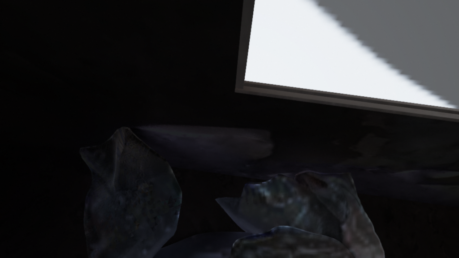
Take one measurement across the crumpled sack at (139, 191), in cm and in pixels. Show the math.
Real span ≈ 15.1 cm
Endpoints: (86, 195), (181, 189)
Span in pixels = √((181 − 86)² + (195 − 189)²) = 95 px
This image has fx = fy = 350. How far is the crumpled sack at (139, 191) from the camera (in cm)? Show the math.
Depth = focal length × real span / span in pixels = 350 × 15.1 / 95 = 55.6 cm
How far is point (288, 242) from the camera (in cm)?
51.3
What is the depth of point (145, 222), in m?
0.567
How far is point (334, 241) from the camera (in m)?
0.537
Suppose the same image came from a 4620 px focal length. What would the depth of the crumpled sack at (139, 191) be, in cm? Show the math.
Depth = focal length × real span / span in pixels = 4620 × 15.1 / 95 = 734.3 cm
